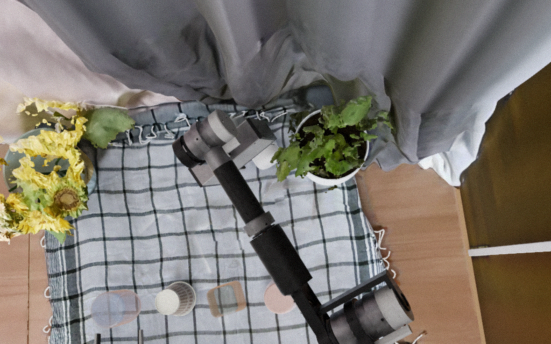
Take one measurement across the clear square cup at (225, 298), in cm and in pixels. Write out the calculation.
True span ≈ 5.9 cm
Edge pixels: (221, 284), (230, 313)
Apparent span = √((230 − 221)² + (313 − 284)²) = 30 px
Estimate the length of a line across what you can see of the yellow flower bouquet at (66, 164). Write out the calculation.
True span ≈ 26.8 cm
Edge pixels: (53, 235), (78, 102)
Apparent span = √((78 − 53)² + (235 − 102)²) = 135 px
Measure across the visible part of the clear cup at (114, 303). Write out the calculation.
True span ≈ 7.1 cm
Edge pixels: (111, 291), (121, 325)
Apparent span = √((121 − 111)² + (325 − 291)²) = 35 px
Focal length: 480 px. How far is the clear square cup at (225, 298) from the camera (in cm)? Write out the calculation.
Distance = focal length × true span / apparent span = 480 × 5.9 / 30 = 94.4 cm
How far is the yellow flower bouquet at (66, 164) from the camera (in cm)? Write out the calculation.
Distance = focal length × true span / apparent span = 480 × 26.8 / 135 = 95.3 cm
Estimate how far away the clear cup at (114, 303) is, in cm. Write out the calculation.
Distance = focal length × true span / apparent span = 480 × 7.1 / 35 = 97.4 cm
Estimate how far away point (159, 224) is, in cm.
108.6
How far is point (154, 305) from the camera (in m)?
1.051
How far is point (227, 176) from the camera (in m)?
0.711
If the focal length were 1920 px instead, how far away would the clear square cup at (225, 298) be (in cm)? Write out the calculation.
Distance = focal length × true span / apparent span = 1920 × 5.9 / 30 = 377.6 cm
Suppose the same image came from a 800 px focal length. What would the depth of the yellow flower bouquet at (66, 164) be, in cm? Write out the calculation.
Distance = focal length × true span / apparent span = 800 × 26.8 / 135 = 158.8 cm
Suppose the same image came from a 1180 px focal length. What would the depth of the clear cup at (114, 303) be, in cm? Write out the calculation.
Distance = focal length × true span / apparent span = 1180 × 7.1 / 35 = 239.4 cm
